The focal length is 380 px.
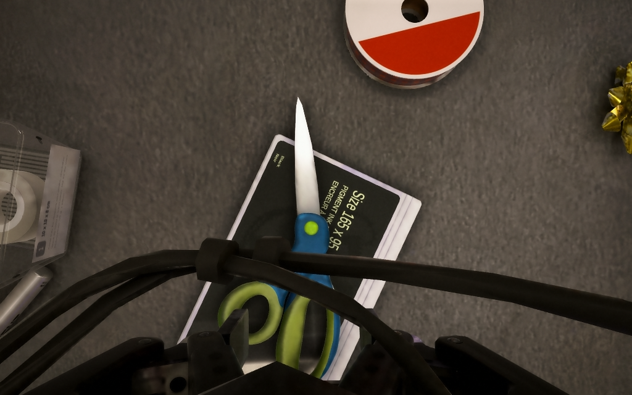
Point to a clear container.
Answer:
(46, 173)

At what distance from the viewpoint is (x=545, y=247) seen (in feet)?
0.981

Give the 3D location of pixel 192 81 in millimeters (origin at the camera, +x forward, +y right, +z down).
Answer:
(295, -95, -90)

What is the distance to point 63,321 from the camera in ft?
0.962

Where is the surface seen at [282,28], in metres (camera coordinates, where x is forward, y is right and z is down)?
(0.296, -0.026, -0.131)

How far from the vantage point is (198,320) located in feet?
0.912

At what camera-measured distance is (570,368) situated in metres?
0.299

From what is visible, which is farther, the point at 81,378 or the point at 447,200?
the point at 447,200

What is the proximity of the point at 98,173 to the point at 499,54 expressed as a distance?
1.066ft

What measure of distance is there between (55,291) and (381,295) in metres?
0.251

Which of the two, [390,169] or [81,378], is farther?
[390,169]

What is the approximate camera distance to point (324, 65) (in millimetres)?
297

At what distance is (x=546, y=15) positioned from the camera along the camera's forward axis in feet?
0.981

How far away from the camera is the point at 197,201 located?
0.968ft

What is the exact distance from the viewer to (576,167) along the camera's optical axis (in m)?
0.298

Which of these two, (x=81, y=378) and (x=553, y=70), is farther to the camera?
(x=553, y=70)

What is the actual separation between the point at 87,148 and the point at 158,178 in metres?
0.059

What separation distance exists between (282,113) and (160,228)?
0.130 meters
